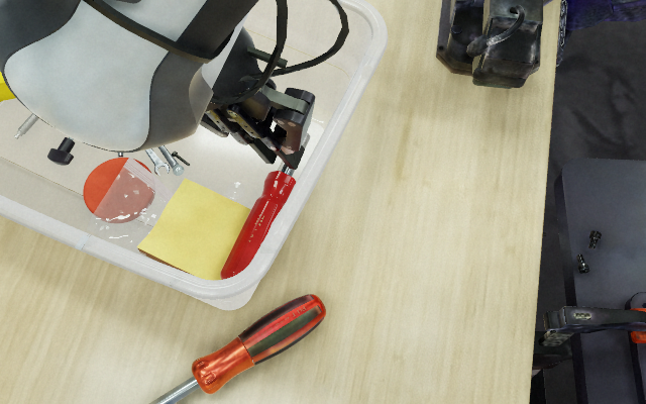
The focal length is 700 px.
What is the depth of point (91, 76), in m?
0.266
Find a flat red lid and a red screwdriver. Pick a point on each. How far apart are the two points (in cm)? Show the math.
Flat red lid: at (114, 166), depth ~ 62.5 cm
Red screwdriver: at (209, 377), depth ~ 52.8 cm
Gap in the image plane ~ 19.2 cm
Depth gap = 62.5 - 52.8 = 9.7 cm
Straight-line distance = sqrt(gap in the image plane**2 + depth gap**2) = sqrt(19.2**2 + 9.7**2) = 21.5 cm
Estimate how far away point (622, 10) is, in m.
0.797
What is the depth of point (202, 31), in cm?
23.2
